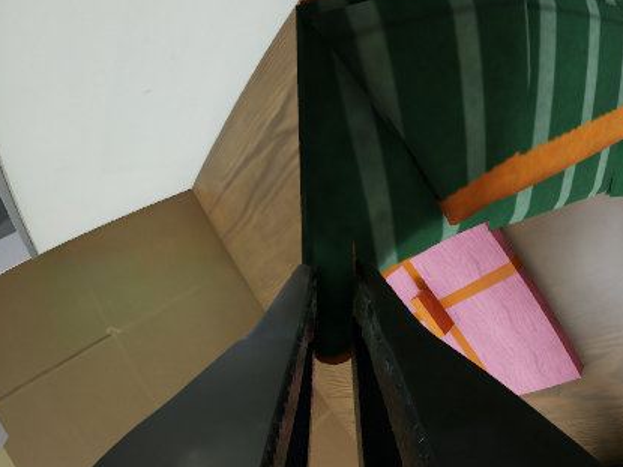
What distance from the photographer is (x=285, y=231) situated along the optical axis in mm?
593

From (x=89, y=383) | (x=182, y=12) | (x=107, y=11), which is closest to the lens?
(x=107, y=11)

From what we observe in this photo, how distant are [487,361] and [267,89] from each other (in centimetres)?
46.2

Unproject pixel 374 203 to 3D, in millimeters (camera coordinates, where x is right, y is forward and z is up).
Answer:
(16, 93, 8)

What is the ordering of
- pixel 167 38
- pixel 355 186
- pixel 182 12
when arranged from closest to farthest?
pixel 355 186 → pixel 182 12 → pixel 167 38

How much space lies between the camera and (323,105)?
8.2 centimetres

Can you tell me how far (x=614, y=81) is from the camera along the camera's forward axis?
96 millimetres

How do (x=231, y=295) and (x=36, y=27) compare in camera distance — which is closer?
(x=36, y=27)

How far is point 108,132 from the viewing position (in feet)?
1.37

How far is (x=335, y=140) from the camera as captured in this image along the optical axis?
0.284 ft

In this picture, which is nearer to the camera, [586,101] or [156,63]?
[586,101]

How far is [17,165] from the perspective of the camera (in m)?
0.34

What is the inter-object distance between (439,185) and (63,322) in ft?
2.21

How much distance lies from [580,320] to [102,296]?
2.392 ft

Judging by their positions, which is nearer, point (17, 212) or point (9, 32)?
point (9, 32)

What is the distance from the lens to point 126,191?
0.59 metres

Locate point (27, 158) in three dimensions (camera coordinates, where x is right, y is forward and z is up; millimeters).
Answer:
(-340, 341, 91)

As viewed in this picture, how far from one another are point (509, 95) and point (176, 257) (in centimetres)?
70.1

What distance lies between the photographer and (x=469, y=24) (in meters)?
0.07

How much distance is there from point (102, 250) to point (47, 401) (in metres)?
0.31

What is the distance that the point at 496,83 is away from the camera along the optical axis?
0.09 metres

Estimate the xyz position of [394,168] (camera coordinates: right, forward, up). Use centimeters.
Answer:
(2.2, 9.4, 1.7)

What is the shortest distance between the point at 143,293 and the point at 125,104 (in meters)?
0.38
